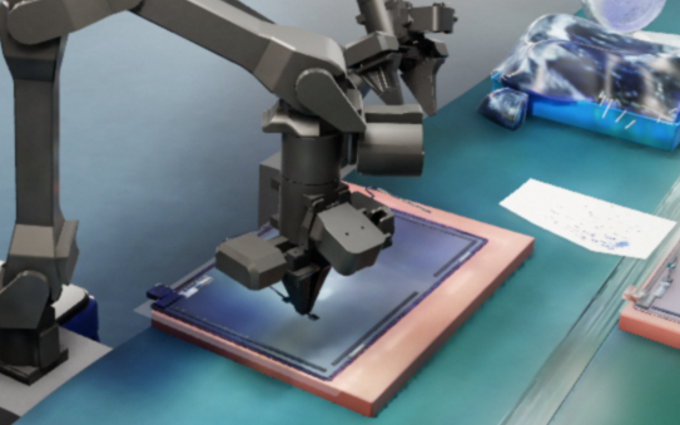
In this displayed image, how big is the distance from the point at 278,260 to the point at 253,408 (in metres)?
0.16

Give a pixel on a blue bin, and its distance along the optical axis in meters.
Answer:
[646,134], 1.762 meters

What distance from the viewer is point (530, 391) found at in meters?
1.21

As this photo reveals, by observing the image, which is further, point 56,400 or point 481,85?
point 481,85

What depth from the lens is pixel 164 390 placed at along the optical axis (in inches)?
46.17

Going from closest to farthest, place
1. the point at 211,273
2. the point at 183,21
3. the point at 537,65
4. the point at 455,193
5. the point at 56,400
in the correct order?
the point at 183,21
the point at 56,400
the point at 211,273
the point at 455,193
the point at 537,65

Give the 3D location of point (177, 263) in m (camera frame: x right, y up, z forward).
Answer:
(-0.393, -0.124, 2.852)

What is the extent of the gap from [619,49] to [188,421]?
104.2cm

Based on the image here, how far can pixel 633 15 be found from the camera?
200.6cm

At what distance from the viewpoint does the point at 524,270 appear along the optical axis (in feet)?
4.68

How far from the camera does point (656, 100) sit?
1756 mm

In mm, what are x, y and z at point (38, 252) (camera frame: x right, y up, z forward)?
(-285, -38, 1110)

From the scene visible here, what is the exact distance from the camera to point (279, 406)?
45.69 inches

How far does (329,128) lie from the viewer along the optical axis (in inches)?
42.70

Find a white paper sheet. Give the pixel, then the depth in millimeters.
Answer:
(595, 231), 1523 millimeters

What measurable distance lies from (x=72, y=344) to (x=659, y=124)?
939mm

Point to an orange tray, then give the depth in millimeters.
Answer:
[451, 316], 1289 millimeters

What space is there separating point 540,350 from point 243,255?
37.4 centimetres

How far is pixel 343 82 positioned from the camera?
105.1 cm

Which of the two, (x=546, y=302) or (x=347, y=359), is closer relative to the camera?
(x=347, y=359)
